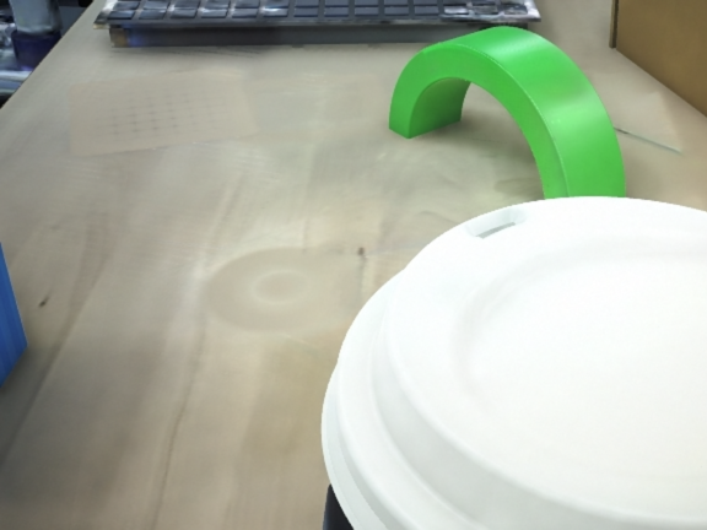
| forward distance from fingertips along the approach axis to the green arch block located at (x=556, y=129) | 35 cm |
